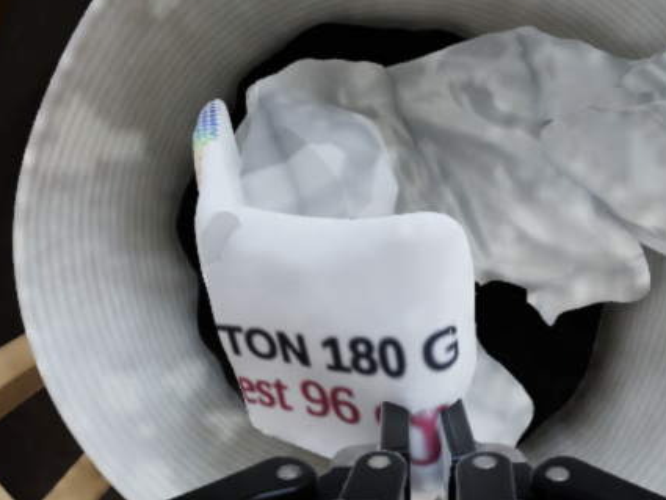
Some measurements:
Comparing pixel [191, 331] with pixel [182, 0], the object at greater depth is pixel [191, 331].
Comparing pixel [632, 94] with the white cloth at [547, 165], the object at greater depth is the white cloth at [547, 165].
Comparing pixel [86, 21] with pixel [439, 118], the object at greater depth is pixel [439, 118].
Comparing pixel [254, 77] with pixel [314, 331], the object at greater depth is pixel [254, 77].
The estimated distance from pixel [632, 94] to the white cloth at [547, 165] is 0.07 metres.
